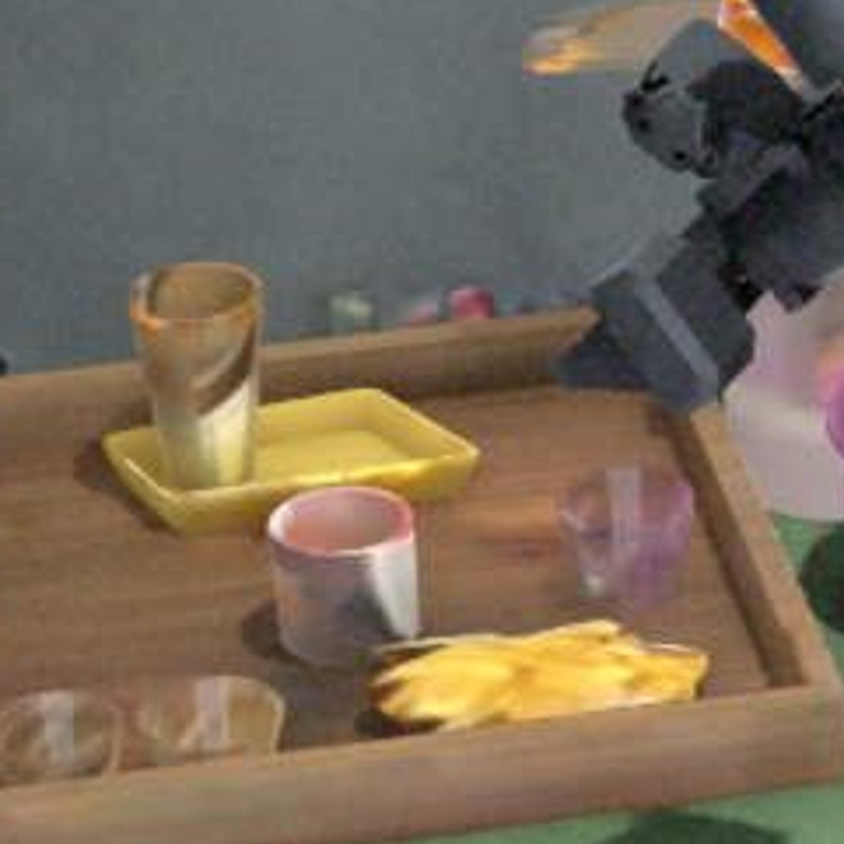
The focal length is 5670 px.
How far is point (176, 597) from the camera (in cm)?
264.1
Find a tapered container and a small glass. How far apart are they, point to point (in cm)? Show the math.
Tapered container: pixel (183, 330), depth ≈ 266.2 cm
Small glass: pixel (621, 506), depth ≈ 264.1 cm
Difference across the image ≈ 22.2 cm
Depth difference = 266.2 − 264.1 = 2.1 cm
Straight-line distance = √(difference across the image² + depth difference²) = √(22.2² + 2.1²) = 22.3 cm
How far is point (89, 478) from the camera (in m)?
2.74
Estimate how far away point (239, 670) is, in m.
2.58
